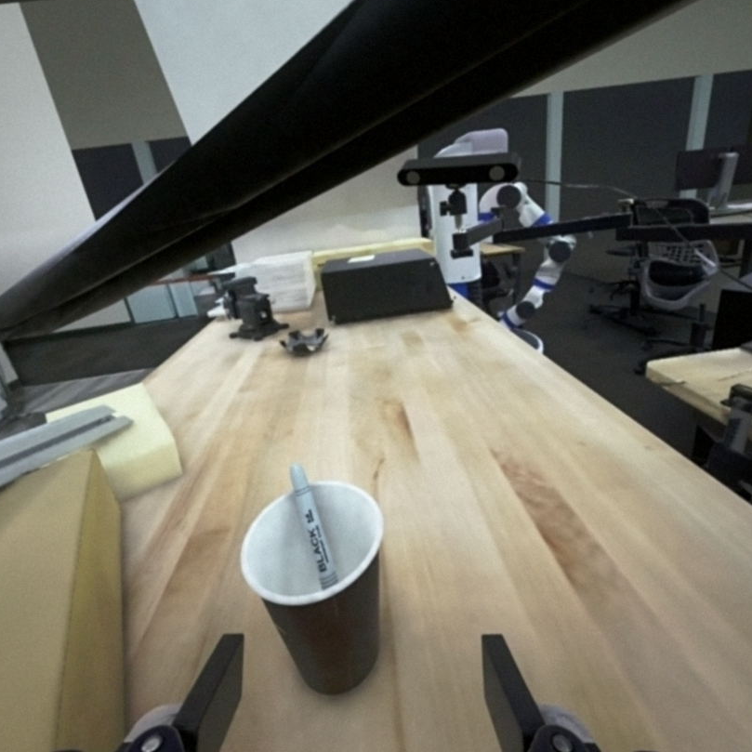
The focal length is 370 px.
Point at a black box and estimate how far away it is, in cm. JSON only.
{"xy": [346, 291], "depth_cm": 96.8}
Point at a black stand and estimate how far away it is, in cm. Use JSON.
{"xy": [241, 304], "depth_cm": 100.4}
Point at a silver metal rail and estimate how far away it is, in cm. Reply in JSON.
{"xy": [34, 443], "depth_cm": 37.9}
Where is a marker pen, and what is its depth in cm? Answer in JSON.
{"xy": [319, 545], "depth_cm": 25.0}
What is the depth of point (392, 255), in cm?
111.3
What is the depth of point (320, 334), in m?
0.88
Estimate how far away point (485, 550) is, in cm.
32.1
